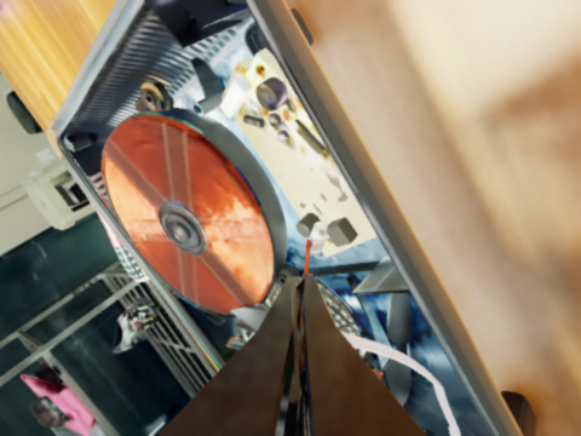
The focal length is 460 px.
- farther object (the copper induction coil near (165, 191) | pixel (120, 15)): the copper induction coil near (165, 191)
- camera depth of pixel (154, 196): 11.8 in
- Euclidean pixel (444, 310)–the copper induction coil near (165, 191): 7.1 in
- depth reading for pixel (111, 59): 9.7 in
- far object pixel (121, 12) vs pixel (168, 183): pixel (168, 183)
- depth at pixel (444, 310): 7.7 in
